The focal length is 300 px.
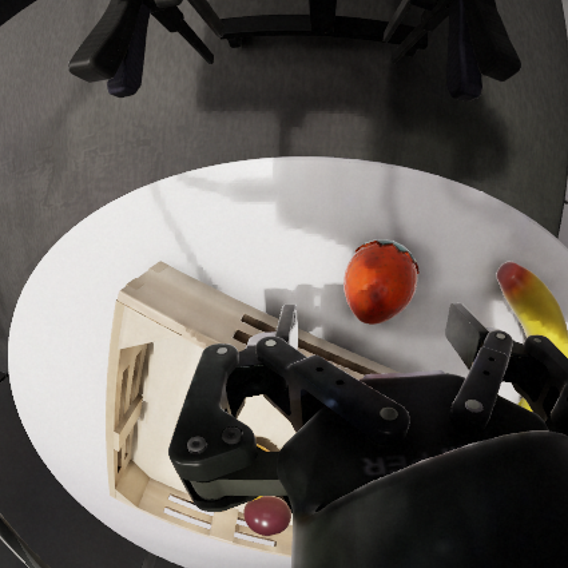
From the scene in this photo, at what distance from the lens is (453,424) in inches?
2.65

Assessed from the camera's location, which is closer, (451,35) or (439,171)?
(451,35)

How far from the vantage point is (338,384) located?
3.28 inches

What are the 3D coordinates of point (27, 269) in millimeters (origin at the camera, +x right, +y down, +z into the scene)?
(-1270, -76, 1112)

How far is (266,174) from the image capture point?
0.173 meters

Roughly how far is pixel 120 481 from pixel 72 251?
0.255m

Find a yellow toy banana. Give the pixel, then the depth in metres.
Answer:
(523,301), 0.154 metres

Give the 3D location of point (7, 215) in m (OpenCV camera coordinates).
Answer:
(-1.376, -0.331, 1.023)

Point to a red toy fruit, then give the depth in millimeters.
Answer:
(384,263), 151 millimeters

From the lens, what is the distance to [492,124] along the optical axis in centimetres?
72.1

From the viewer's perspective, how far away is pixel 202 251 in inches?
7.66

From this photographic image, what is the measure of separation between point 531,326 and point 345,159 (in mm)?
173

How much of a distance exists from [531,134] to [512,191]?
9.31 inches

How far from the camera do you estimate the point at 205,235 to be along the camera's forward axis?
19.0 centimetres

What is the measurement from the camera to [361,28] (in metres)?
0.581

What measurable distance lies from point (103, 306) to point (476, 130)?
3.452 ft

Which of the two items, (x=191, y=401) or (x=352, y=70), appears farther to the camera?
(x=352, y=70)

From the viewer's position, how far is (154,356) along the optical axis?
0.737ft

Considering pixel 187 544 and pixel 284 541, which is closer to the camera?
pixel 284 541
